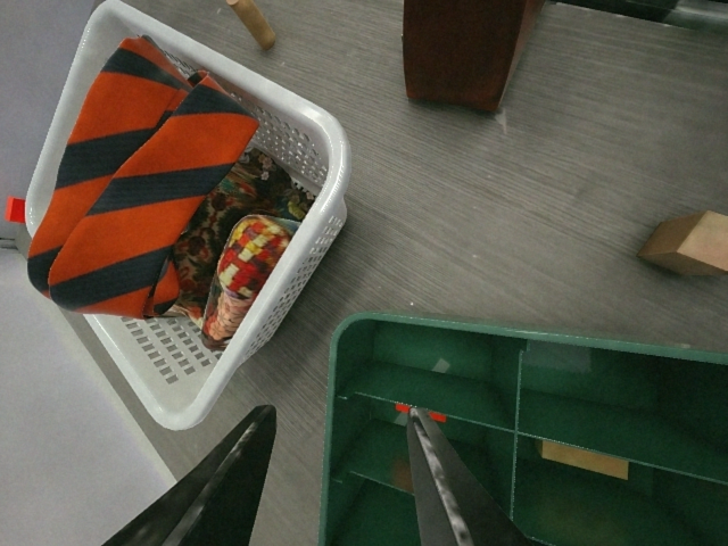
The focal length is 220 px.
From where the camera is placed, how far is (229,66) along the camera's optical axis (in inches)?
6.15

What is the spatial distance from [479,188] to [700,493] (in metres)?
0.245

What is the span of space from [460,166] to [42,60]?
2.744 feet

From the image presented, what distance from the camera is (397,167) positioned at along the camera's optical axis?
225mm

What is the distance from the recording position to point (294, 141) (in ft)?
0.584

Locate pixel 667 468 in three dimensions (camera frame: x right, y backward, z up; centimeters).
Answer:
(15.3, -10.9, -9.8)

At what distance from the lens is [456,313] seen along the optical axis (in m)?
0.204

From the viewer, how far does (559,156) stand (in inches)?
7.17

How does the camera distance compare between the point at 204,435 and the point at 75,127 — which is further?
the point at 204,435

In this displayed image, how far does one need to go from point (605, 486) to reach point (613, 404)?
60 mm

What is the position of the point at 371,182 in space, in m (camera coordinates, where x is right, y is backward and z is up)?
(0.008, -0.233, 0.097)

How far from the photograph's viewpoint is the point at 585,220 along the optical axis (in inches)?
6.92

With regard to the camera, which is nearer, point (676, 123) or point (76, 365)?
point (676, 123)

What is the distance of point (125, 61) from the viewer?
11.6cm

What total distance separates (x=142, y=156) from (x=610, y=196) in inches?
12.59

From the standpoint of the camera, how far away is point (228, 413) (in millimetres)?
288

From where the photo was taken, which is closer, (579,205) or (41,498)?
(579,205)
